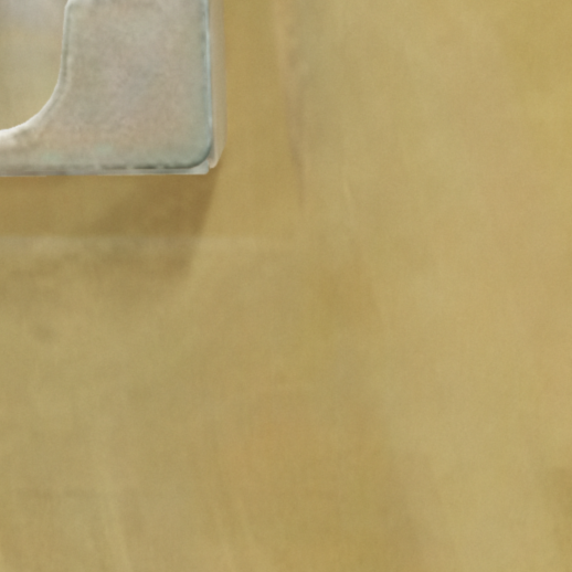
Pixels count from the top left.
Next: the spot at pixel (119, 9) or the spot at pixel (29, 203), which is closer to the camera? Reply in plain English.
Going with the spot at pixel (119, 9).
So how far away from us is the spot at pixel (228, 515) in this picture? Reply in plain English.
Close to 0.239 meters.
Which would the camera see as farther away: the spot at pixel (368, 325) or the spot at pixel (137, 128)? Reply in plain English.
That would be the spot at pixel (368, 325).
